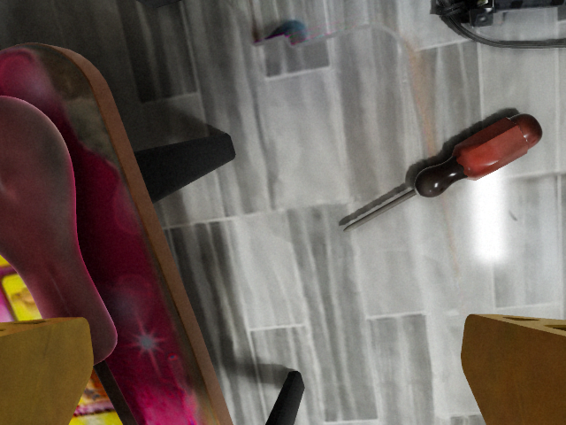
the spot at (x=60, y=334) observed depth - 0.092 meters
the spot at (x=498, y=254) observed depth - 0.445 meters
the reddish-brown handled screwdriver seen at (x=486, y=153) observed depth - 0.390 meters
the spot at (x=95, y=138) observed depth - 0.148 meters
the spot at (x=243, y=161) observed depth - 0.453 meters
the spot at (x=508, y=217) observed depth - 0.435 meters
